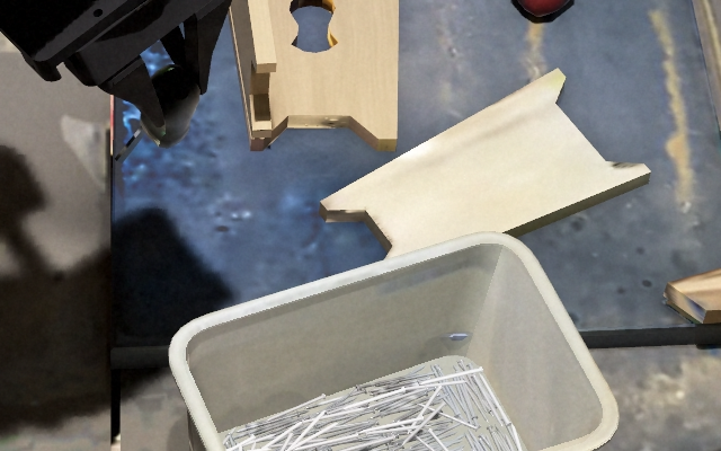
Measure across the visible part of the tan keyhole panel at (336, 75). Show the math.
Physical size ~ 8.4 cm
Opposite edges: (237, 75), (397, 75)
Size in pixels = 397 - 237 = 160 px
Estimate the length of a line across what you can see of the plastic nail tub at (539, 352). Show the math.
Physical size ~ 18.7 cm
Opposite edges: (171, 341), (583, 341)
Size in pixels = 583 - 171 = 412 px
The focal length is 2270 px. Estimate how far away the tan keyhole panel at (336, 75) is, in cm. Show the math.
Depth = focal length * physical size / size in pixels = 2270 * 8.4 / 160 = 119.2 cm
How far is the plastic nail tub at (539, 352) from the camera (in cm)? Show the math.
Depth = focal length * physical size / size in pixels = 2270 * 18.7 / 412 = 103.0 cm
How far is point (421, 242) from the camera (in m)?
1.122
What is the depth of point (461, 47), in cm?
121.9
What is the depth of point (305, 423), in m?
1.076
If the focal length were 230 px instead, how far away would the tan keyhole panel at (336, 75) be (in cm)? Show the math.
Depth = focal length * physical size / size in pixels = 230 * 8.4 / 160 = 12.1 cm
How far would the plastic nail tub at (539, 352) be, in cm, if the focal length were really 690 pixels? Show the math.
Depth = focal length * physical size / size in pixels = 690 * 18.7 / 412 = 31.3 cm
